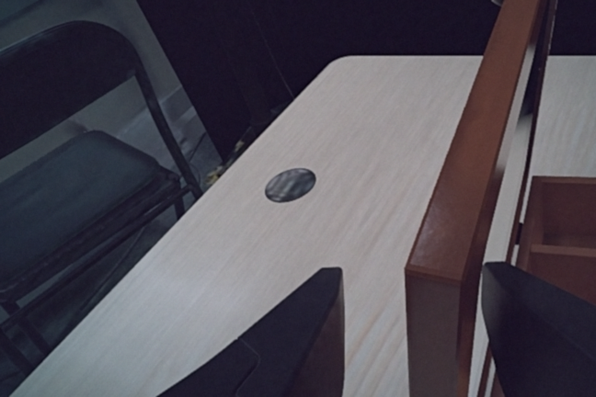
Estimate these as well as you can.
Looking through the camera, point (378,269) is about 41.1cm away.
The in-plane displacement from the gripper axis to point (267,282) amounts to 7.9cm left and 15.3cm down.
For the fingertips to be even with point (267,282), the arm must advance 28.4cm.
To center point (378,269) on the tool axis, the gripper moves 0.6cm right and 13.6cm down.
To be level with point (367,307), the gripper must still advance 24.1cm.
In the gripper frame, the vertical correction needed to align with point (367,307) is 14.9cm down.
